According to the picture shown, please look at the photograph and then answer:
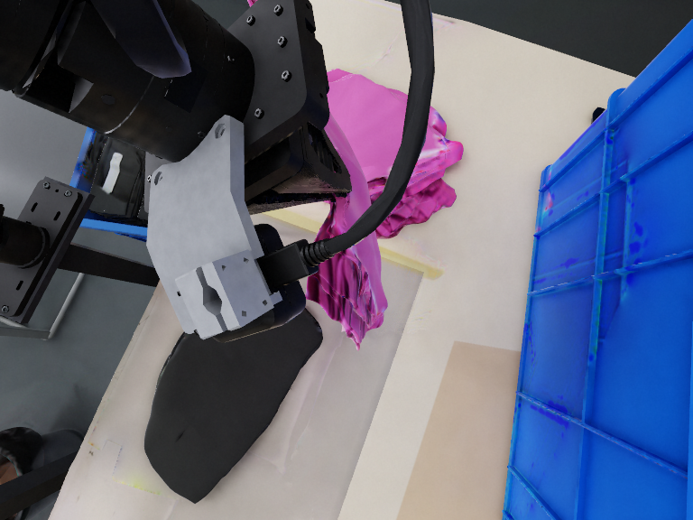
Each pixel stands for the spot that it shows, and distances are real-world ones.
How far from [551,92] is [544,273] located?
30.2 cm

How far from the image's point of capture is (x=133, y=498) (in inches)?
18.51

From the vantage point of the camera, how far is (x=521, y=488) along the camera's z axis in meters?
0.421

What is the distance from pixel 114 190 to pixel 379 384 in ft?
3.079

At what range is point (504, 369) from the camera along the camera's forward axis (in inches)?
18.97

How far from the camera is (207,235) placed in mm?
126

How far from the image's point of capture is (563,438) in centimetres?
35.3

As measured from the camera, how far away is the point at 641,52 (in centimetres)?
137.8

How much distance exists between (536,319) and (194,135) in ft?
1.537

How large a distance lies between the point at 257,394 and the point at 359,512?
0.199 m

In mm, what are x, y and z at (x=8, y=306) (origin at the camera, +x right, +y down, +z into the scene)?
(-489, 67, 513)

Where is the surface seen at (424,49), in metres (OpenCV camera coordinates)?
(0.020, -0.054, 0.091)

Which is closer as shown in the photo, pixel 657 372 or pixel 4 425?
pixel 657 372

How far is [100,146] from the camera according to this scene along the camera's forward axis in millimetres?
1014

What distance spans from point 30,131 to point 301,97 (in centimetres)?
186.3

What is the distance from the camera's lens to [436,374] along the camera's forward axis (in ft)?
1.590

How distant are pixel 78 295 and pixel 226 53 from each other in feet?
4.934

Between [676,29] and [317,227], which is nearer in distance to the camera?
[317,227]

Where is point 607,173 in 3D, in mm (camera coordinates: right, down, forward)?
(263, -87, 357)

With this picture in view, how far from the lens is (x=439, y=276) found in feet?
1.670

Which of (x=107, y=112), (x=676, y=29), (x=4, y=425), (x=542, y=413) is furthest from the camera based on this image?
(x=676, y=29)

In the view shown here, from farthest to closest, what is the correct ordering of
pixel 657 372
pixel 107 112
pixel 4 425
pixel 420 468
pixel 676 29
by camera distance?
1. pixel 676 29
2. pixel 4 425
3. pixel 420 468
4. pixel 657 372
5. pixel 107 112

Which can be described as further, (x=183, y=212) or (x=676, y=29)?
(x=676, y=29)
